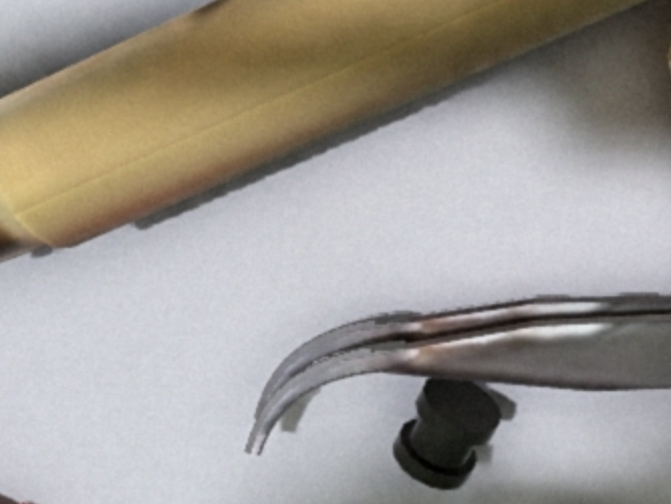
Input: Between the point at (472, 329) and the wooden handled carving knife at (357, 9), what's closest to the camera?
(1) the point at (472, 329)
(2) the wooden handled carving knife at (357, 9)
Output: (2)
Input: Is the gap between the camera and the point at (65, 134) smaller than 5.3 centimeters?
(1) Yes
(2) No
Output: (2)
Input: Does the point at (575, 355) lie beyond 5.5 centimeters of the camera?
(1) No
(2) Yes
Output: (2)
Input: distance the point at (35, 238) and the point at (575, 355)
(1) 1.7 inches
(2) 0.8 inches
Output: (1)
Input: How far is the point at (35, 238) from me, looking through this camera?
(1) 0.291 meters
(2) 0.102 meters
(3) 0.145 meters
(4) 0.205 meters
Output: (2)
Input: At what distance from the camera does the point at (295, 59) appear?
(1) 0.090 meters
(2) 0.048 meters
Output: (1)
